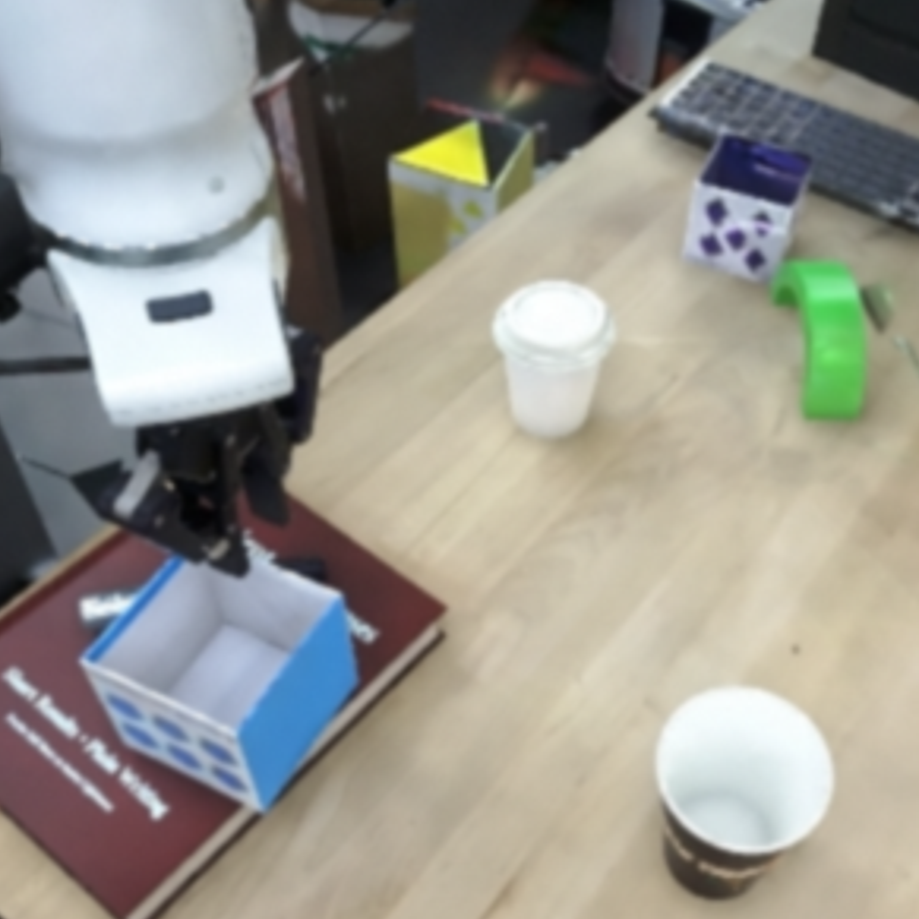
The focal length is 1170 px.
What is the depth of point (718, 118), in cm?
108.7
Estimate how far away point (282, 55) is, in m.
1.883
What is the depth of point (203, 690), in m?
0.662
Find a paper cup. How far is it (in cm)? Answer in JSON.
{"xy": [731, 772], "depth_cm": 66.2}
